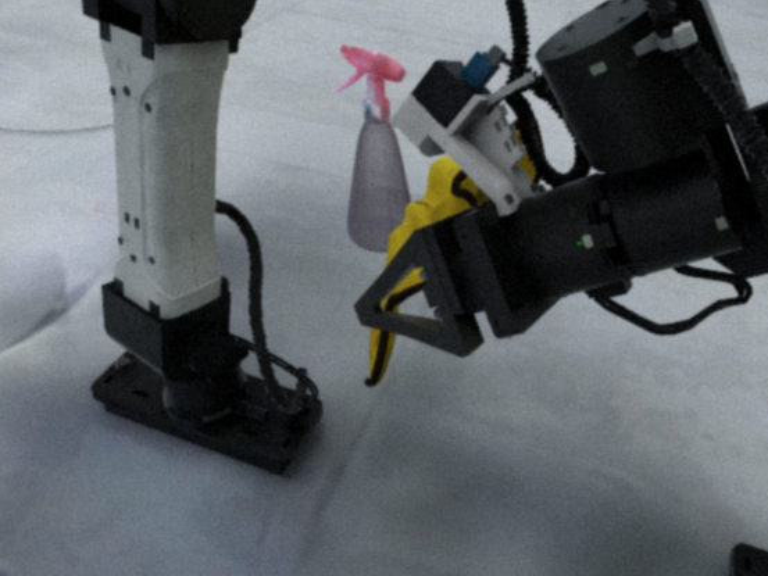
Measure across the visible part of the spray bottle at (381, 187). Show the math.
Physical size ≈ 7.1 cm
Opposite edges: (351, 183), (409, 191)
Apparent size = √((409 − 351)² + (191 − 183)²) = 59 px
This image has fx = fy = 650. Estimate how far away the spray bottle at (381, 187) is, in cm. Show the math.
Depth = focal length × physical size ÷ apparent size = 650 × 7.1 ÷ 59 = 78.2 cm
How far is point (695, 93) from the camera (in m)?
0.27
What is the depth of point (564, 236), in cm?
31.7
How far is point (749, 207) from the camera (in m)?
0.30
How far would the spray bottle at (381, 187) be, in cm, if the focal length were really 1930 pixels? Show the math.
Depth = focal length × physical size ÷ apparent size = 1930 × 7.1 ÷ 59 = 232.3 cm
